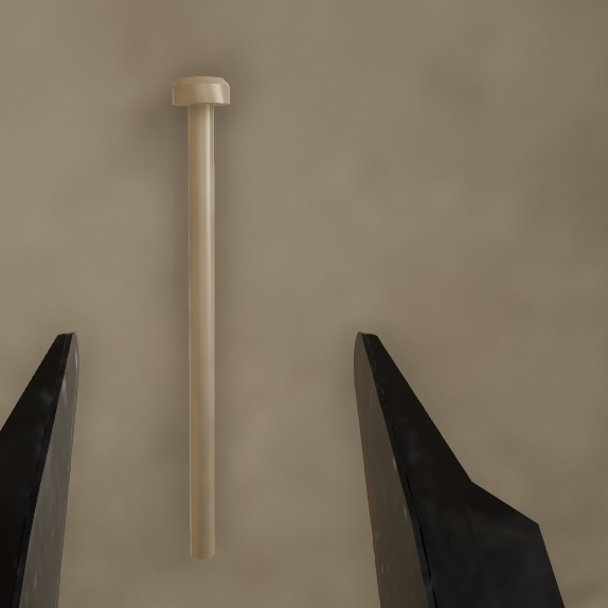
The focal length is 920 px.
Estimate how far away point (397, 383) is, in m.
0.106
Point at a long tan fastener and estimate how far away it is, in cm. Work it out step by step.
Pixel: (202, 273)
Edges: (201, 76), (201, 559)
Span in pixels = 559 - 76 = 483 px
Actual span ≈ 6.9 cm
Depth = focal length * actual span / span in pixels = 920 * 6.9 / 483 = 13.1 cm
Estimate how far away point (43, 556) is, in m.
0.093
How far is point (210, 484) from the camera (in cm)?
13.5
